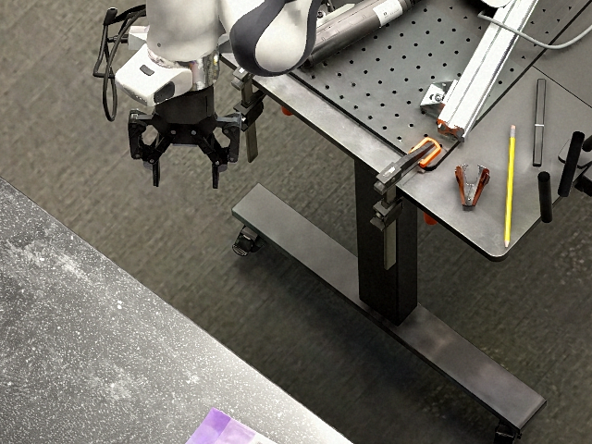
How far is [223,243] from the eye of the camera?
15.256 feet

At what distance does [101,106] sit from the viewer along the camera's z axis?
15.697ft

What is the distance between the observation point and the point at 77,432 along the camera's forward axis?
3557 mm

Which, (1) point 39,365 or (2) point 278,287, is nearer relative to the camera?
(1) point 39,365

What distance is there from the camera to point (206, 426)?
3549 mm

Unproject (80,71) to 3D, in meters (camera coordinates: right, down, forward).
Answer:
(-0.364, -0.255, 4.819)

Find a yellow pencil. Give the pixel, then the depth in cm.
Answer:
[507,239], 376.4 cm

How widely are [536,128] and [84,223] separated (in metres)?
1.086

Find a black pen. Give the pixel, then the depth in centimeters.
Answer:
(540, 122), 384.1 centimeters

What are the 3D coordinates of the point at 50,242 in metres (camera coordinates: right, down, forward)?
(-0.318, 0.027, 3.686)

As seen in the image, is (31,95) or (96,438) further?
(31,95)

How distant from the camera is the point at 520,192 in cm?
380.3

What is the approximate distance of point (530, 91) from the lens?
3.876 meters

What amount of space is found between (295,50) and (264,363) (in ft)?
4.169

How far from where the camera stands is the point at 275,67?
3354 mm

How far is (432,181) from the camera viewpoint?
12.527 feet

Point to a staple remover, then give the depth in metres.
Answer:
(469,201), 3.787 metres

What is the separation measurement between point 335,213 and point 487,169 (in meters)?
0.900

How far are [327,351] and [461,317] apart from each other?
221mm

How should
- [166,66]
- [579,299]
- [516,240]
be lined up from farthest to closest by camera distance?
[579,299] → [516,240] → [166,66]
